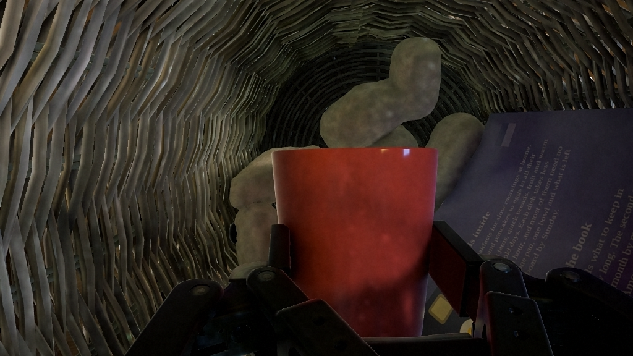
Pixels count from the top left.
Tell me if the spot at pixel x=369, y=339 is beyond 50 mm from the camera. yes
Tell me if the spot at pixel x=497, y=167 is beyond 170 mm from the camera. yes
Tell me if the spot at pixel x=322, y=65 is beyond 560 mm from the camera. no
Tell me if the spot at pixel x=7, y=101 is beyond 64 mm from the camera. yes
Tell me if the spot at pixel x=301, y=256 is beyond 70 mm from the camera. yes
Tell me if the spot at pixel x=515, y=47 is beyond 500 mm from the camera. no
